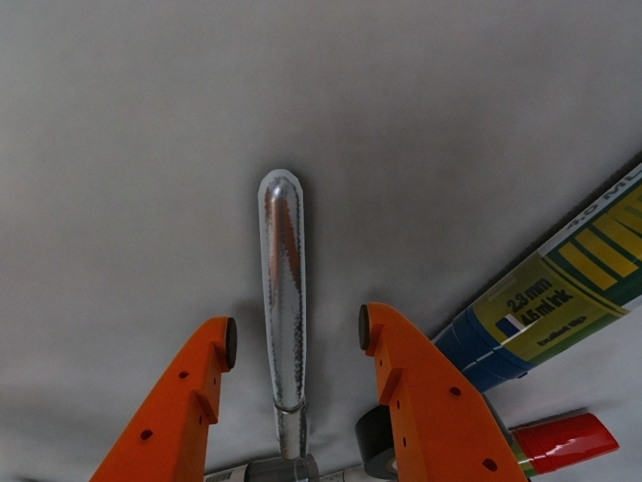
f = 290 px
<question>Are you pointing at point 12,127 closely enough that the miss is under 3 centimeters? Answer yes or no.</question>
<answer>No.</answer>
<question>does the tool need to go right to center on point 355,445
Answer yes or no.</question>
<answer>Yes.</answer>
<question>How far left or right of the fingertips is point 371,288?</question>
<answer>Right 2.3 centimeters.</answer>
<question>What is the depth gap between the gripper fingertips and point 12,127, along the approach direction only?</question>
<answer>~0.9 centimeters.</answer>
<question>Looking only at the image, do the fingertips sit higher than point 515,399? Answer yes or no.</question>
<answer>Yes.</answer>
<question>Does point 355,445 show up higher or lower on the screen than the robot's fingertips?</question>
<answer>Lower.</answer>
